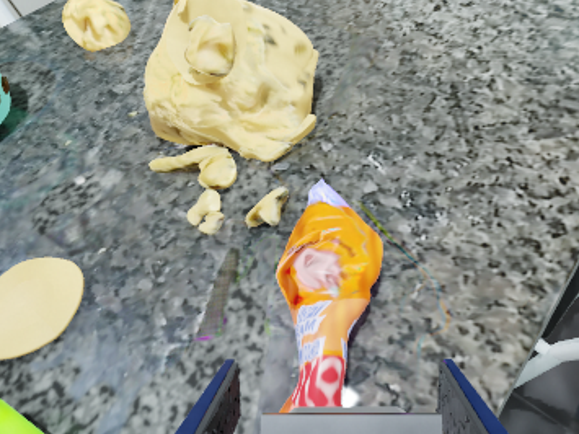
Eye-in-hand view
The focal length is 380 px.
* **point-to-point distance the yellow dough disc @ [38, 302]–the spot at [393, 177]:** 273 mm
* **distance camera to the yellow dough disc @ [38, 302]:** 279 mm
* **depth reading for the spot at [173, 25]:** 322 mm
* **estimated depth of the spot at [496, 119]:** 316 mm
